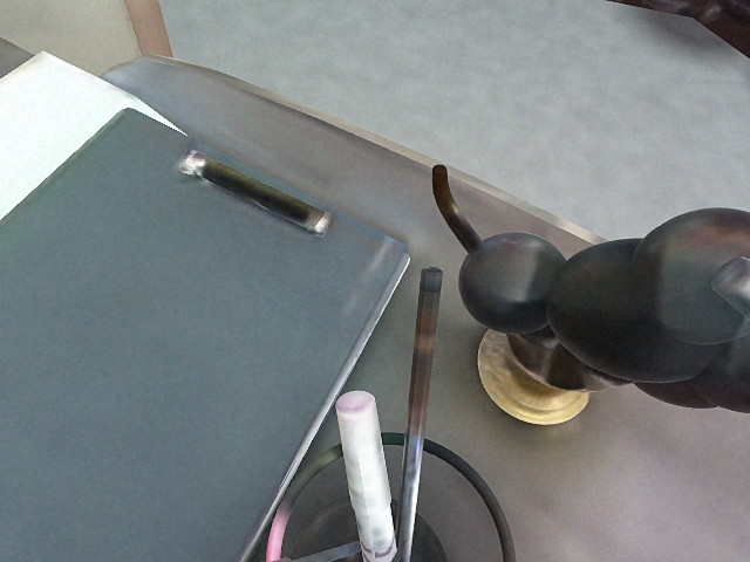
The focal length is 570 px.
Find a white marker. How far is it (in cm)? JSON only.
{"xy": [376, 520], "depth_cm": 22.0}
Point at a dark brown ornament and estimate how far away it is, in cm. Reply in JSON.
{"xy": [635, 306], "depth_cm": 22.1}
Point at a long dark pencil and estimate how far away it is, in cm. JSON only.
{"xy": [417, 397], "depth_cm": 20.8}
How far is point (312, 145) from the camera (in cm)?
42.2
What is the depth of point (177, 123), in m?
0.421
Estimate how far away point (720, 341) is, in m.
0.214
